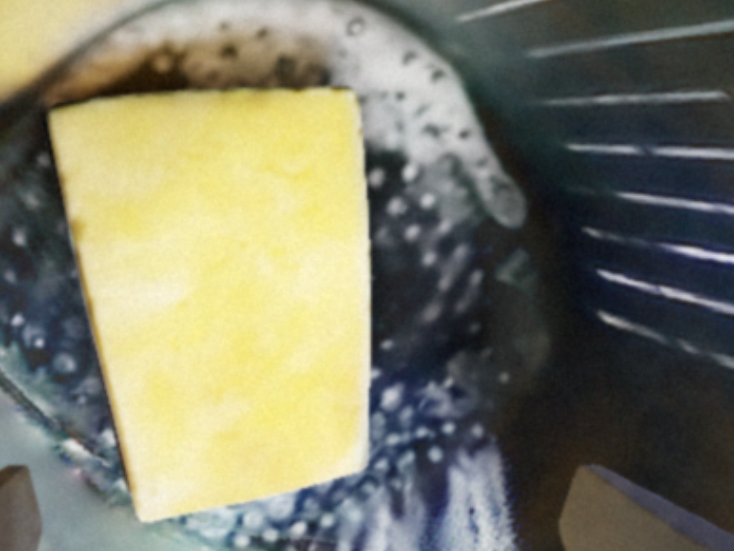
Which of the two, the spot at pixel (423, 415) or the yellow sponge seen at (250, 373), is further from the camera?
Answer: Ranking the spot at pixel (423, 415) and the yellow sponge seen at (250, 373) by depth, the farther comes out as the spot at pixel (423, 415).
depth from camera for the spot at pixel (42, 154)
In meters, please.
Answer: The camera sees the spot at pixel (42, 154) at a depth of 0.139 m.
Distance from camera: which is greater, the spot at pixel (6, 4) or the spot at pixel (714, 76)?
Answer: In terms of distance to the camera, between the spot at pixel (6, 4) and the spot at pixel (714, 76) the larger belongs to the spot at pixel (714, 76).
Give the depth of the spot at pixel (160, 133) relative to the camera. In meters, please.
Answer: The distance from the camera to the spot at pixel (160, 133) is 0.130 m.
